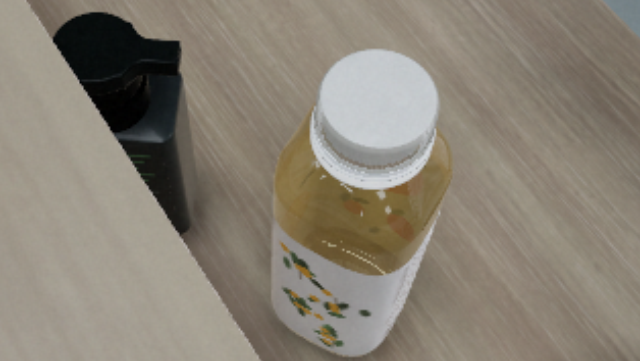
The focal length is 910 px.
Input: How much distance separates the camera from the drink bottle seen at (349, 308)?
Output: approximately 37.3 centimetres
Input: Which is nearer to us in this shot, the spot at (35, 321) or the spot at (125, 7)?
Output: the spot at (35, 321)
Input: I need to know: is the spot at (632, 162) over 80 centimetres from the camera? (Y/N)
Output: N
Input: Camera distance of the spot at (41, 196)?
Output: approximately 17.2 centimetres
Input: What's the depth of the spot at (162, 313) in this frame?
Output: approximately 16.3 centimetres
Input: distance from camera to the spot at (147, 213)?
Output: approximately 17.2 centimetres
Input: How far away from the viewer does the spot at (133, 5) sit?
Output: approximately 53.2 centimetres
